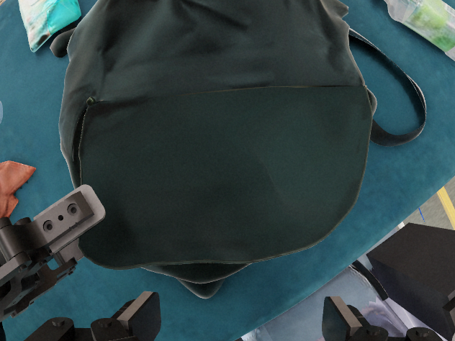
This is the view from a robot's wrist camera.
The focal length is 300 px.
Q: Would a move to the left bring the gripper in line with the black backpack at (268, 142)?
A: nope
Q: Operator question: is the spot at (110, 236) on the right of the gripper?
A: nope
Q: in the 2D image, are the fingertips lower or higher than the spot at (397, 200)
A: lower
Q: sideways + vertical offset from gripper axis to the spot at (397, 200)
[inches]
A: right 7.3 in and up 1.7 in
